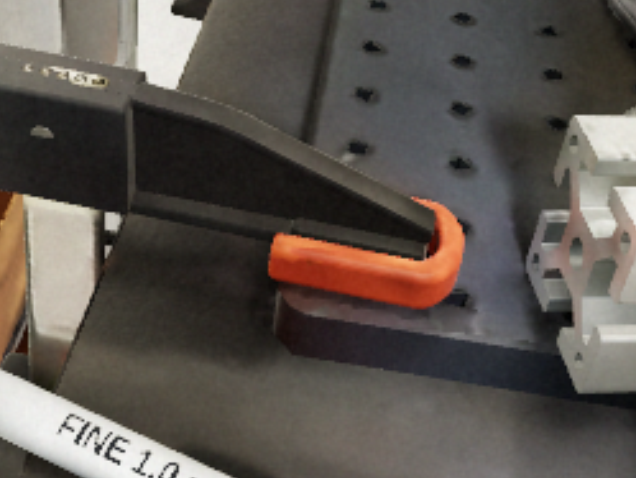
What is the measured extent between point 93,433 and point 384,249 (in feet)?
0.236

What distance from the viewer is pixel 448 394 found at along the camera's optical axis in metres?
0.239

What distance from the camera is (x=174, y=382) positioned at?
23.2cm

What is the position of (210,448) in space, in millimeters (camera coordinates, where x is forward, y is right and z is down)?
(219, -21, 40)

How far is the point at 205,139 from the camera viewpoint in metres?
0.233

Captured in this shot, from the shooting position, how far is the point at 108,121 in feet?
0.748

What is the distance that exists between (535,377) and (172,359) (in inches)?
2.97

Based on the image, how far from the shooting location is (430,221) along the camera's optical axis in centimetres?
23.9

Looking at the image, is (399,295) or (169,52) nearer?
(399,295)

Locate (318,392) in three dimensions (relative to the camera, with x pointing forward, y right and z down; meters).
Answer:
(0.235, 0.000, 0.031)

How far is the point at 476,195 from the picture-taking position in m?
0.275

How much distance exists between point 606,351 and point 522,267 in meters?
0.042

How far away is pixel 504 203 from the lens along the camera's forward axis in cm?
27.4

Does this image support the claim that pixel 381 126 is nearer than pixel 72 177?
No

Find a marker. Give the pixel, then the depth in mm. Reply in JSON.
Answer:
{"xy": [85, 456], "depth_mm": 202}

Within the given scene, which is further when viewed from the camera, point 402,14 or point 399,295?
point 402,14

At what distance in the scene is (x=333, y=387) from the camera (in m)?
0.236

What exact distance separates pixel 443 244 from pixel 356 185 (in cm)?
2.3
